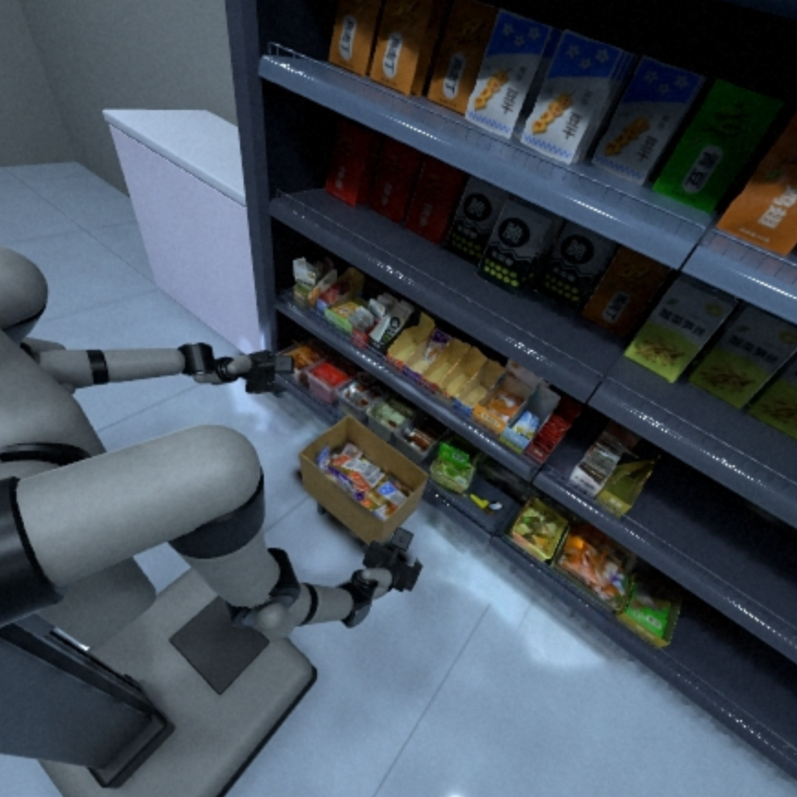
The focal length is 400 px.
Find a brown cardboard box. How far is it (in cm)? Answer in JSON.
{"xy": [328, 493], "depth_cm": 132.2}
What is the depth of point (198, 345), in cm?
80.6
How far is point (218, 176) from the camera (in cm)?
147.7
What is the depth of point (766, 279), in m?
0.711
